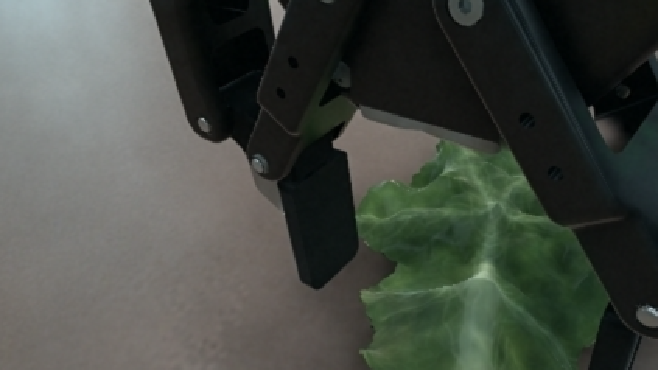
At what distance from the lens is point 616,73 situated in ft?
0.244

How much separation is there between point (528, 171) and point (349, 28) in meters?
0.038

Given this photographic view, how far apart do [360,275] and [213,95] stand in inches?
3.25

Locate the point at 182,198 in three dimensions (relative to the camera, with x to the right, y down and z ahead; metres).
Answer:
(-0.062, 0.006, 0.242)

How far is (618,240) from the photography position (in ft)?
0.268

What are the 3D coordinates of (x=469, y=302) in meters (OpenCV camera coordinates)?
(0.034, 0.029, 0.131)

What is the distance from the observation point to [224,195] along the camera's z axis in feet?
0.788

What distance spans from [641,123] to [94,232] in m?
0.207

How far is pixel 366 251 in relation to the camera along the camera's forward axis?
19.9 centimetres

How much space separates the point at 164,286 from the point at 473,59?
0.501 feet

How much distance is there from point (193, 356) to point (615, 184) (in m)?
0.136

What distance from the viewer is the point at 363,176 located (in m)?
0.238

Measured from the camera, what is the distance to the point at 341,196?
0.156 m

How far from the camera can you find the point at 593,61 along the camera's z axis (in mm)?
74

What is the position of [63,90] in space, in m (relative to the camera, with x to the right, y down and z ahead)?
(-0.162, -0.057, 0.356)

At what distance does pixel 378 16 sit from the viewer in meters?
0.094

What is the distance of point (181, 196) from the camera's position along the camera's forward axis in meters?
0.243
